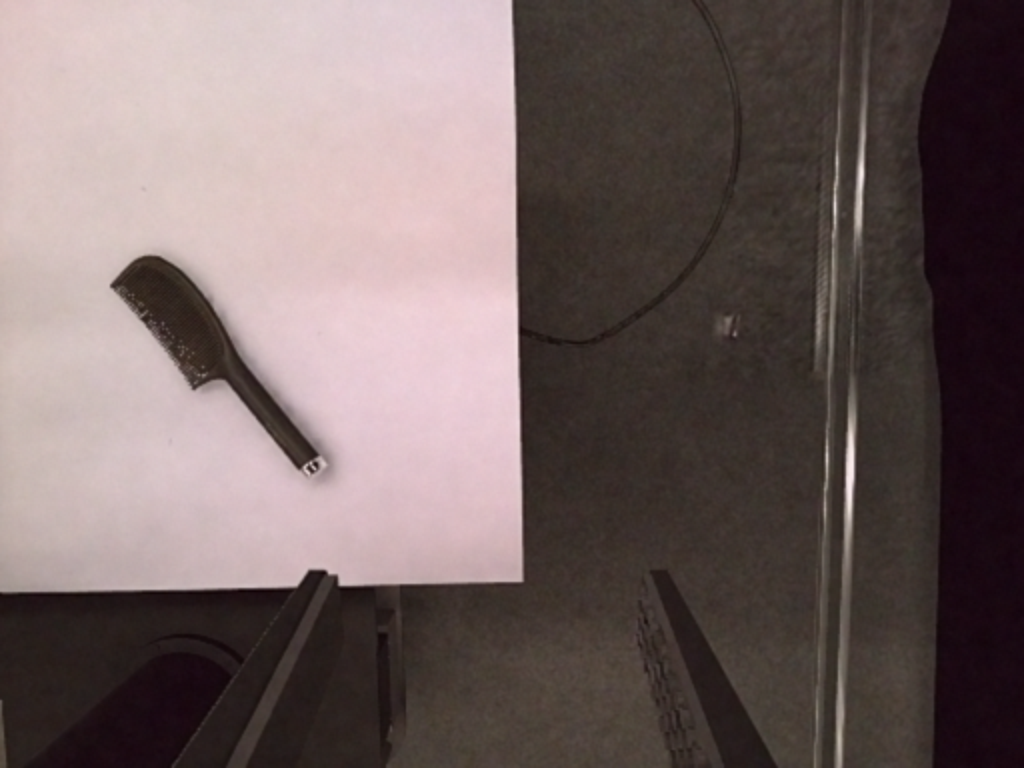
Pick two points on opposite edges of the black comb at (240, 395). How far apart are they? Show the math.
True size ≈ 21.5 cm
Endpoints: (133, 260), (307, 479)
Apparent size = √((307 - 133)² + (479 - 260)²) = 280 px
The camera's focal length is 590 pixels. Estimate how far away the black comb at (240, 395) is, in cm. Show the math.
Distance from the camera = focal length × true size / apparent size = 590 × 21.5 / 280 = 45.3 cm
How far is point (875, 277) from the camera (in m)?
1.065
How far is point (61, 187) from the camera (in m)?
0.451
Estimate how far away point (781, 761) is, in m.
1.127
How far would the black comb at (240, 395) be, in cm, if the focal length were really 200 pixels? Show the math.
Distance from the camera = focal length × true size / apparent size = 200 × 21.5 / 280 = 15.4 cm
